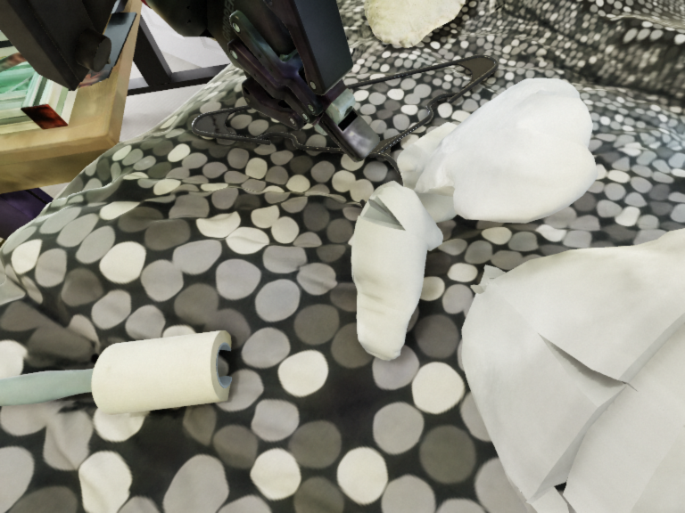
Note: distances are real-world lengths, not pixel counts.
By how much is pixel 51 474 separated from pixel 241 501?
0.547ft

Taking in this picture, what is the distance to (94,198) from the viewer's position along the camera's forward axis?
415 mm

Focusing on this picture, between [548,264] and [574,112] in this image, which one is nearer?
[574,112]

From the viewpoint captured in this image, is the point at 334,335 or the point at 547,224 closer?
the point at 334,335

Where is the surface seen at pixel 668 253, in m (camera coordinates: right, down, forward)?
(0.134, -0.001, 0.142)

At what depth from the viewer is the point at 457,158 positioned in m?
0.224

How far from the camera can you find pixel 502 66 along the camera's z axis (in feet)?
1.639

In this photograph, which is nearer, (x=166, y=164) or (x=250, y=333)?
(x=250, y=333)

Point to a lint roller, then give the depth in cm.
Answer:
(149, 380), 28.3 cm

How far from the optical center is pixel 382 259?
25.8 centimetres

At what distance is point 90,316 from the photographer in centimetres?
33.9

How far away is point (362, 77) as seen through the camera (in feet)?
1.605

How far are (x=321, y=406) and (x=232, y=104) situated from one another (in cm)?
42.1

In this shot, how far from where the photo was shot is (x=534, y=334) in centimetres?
16.1

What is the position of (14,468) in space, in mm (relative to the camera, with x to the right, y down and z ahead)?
(-278, 180, 293)

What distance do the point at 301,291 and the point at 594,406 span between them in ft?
0.857

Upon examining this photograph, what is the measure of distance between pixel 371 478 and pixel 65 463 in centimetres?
26.5

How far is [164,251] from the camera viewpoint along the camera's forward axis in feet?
1.122

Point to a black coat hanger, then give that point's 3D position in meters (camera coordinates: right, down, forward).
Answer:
(483, 69), at (0.192, -0.256, 0.469)
